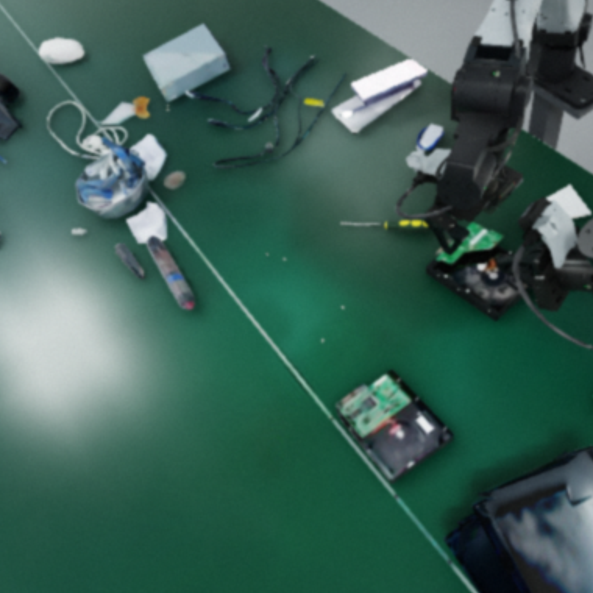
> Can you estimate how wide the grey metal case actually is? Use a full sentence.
For the grey metal case, the width is 16.7 centimeters.
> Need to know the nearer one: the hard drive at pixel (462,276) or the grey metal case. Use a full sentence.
For the hard drive at pixel (462,276) versus the grey metal case, closer to the camera is the hard drive.
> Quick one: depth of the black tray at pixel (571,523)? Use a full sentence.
Seen from the camera, the black tray at pixel (571,523) lies at a depth of 71.0 centimeters.
